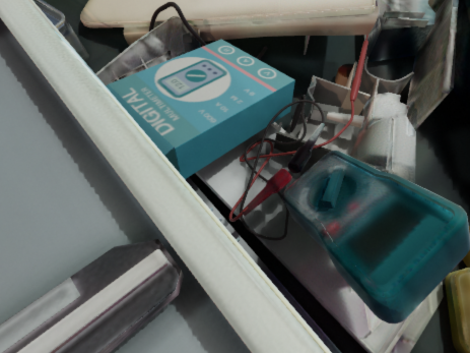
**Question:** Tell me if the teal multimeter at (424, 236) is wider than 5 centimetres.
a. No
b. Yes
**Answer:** b

